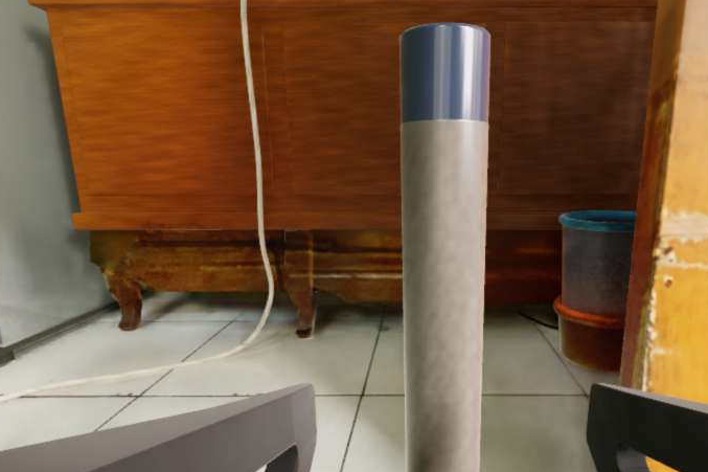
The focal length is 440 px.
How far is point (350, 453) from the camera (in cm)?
63.0
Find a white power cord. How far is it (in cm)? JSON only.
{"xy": [33, 389], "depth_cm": 79.5}
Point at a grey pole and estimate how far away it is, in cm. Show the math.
Pixel: (450, 390)
Edge pixels: (403, 316), (482, 316)
Size in pixels = 482 − 403 = 79 px
Actual size ≈ 2.3 cm
Distance = focal length × actual size ÷ size in pixels = 440 × 2.3 ÷ 79 = 12.8 cm
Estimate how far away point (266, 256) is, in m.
0.978
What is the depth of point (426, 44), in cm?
10.7
